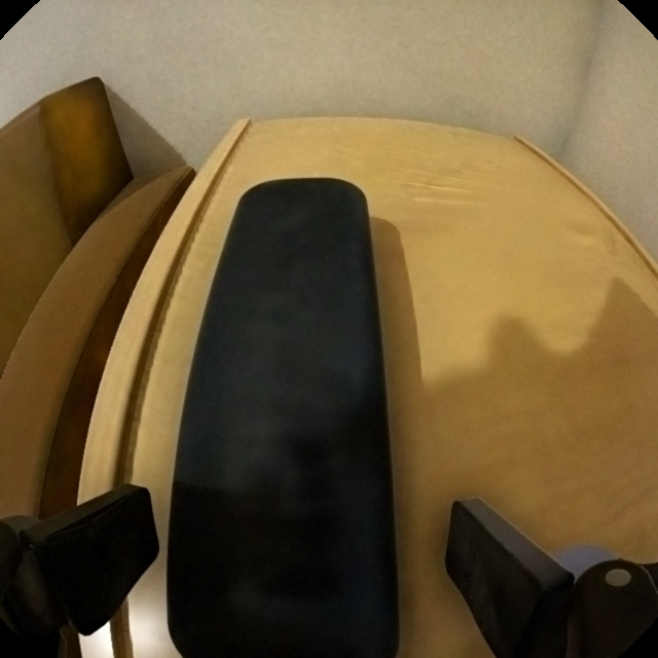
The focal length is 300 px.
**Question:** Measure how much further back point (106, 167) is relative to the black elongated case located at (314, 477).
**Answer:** 22.0 centimetres more distance.

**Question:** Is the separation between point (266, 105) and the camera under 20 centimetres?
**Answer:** No

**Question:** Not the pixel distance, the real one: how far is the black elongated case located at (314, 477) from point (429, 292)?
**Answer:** Best guess: 9.6 centimetres.

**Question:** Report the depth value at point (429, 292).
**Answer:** Depth: 12.6 centimetres.

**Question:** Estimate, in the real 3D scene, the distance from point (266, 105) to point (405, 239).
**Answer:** Close to 29.7 centimetres.

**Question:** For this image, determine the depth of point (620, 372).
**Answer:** Depth: 9.8 centimetres.

